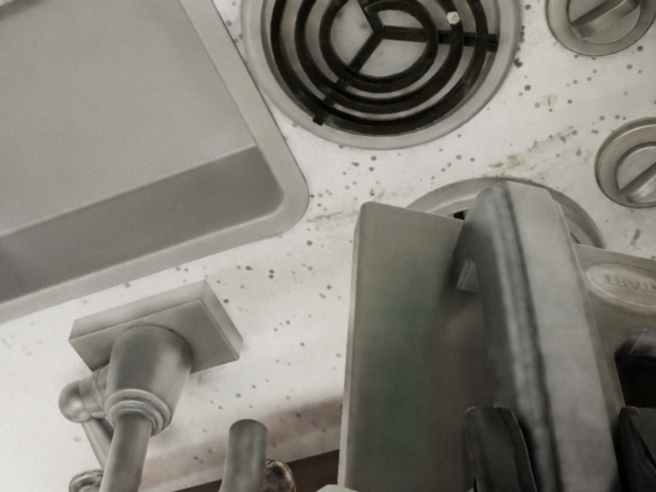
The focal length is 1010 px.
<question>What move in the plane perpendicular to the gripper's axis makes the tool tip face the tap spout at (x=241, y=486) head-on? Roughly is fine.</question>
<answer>left 9 cm / down 14 cm</answer>
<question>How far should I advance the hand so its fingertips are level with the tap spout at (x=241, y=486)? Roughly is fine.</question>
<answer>26 cm</answer>
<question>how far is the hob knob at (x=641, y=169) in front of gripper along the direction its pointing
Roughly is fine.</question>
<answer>37 cm</answer>
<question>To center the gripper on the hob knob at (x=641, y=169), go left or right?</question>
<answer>right</answer>
